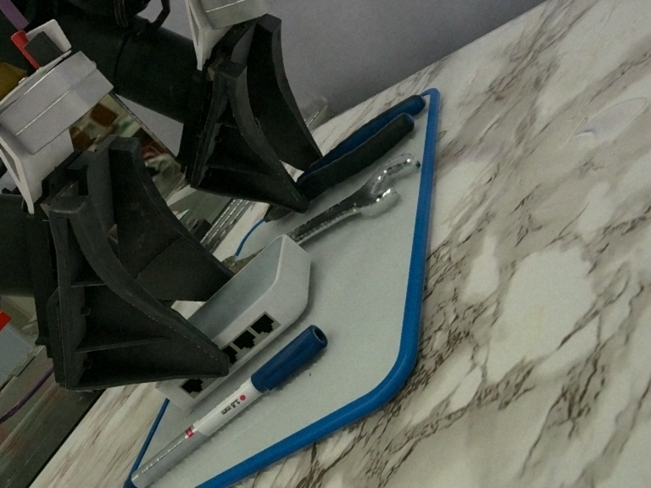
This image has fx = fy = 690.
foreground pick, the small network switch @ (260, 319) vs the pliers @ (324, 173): small network switch
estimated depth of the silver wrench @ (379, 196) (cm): 38.5
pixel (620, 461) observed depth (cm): 16.8
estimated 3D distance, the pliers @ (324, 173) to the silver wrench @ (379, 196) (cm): 10.7
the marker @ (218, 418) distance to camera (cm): 34.0
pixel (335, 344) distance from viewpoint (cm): 31.8
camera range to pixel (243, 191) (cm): 50.0
